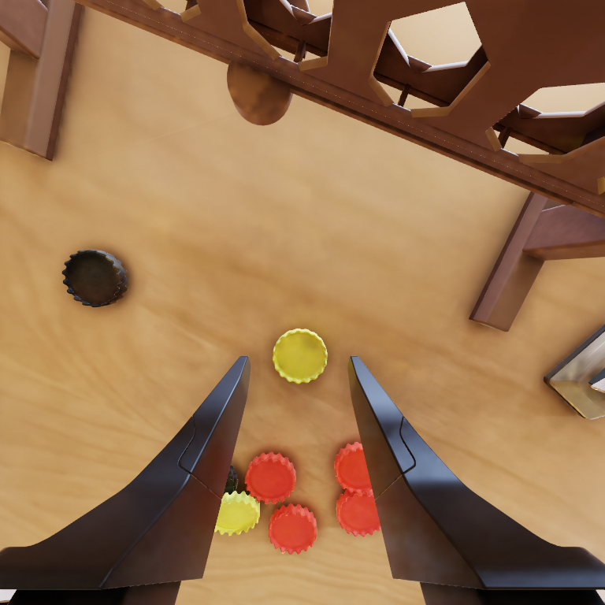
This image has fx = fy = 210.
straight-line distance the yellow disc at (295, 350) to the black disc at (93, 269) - 12 centimetres.
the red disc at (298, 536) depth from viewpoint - 14 centimetres.
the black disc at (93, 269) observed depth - 12 centimetres.
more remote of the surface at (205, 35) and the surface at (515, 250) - The surface at (515, 250).
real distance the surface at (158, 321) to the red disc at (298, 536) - 17 centimetres.
